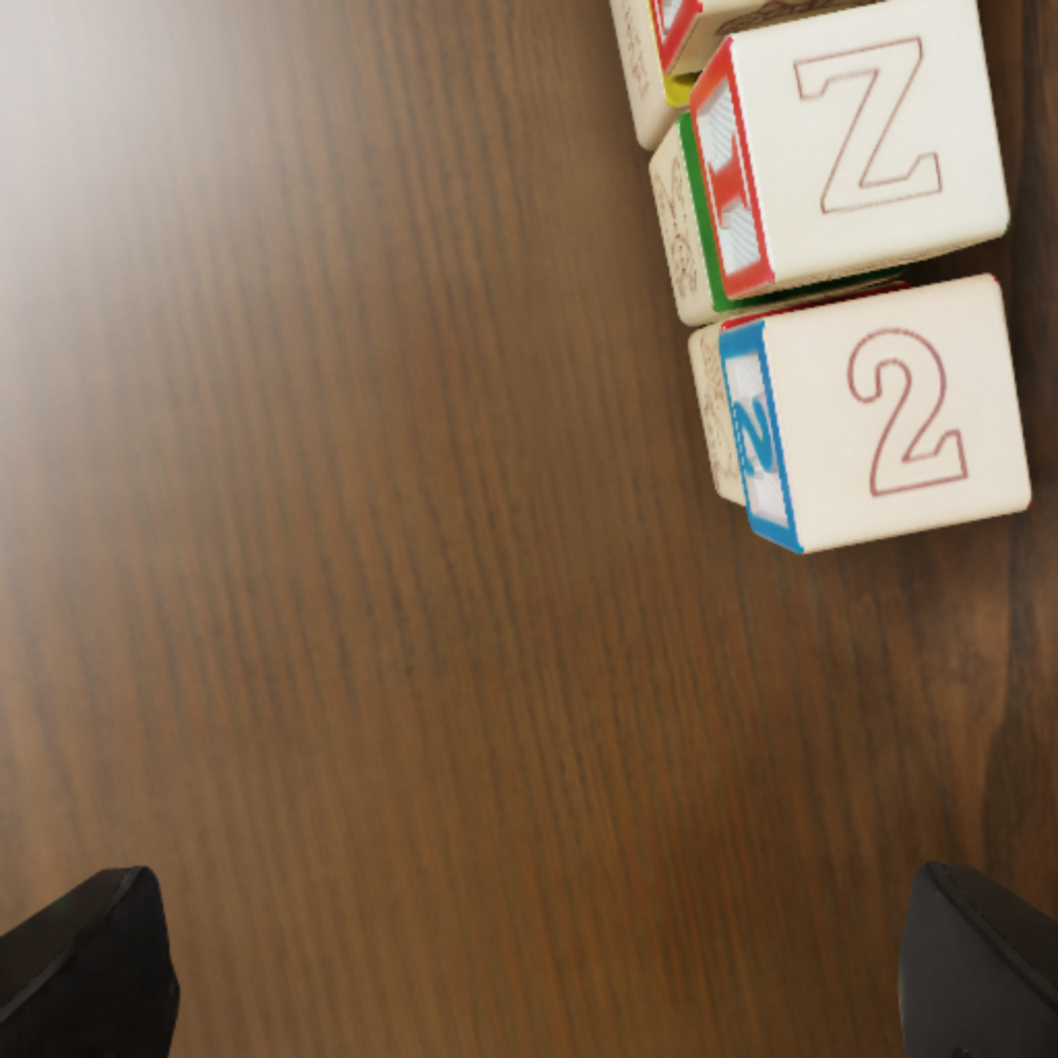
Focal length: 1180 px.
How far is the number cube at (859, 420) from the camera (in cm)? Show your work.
Real size ~ 3.8 cm
Endpoints: (736, 444), (1016, 390)
Apparent size = sqrt((1016 - 736)**2 + (444 - 390)**2) = 285 px
Depth = focal length * real size / apparent size = 1180 * 3.8 / 285 = 15.7 cm
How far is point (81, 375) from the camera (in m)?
0.201
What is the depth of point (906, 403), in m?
0.145
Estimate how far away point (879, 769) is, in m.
0.212
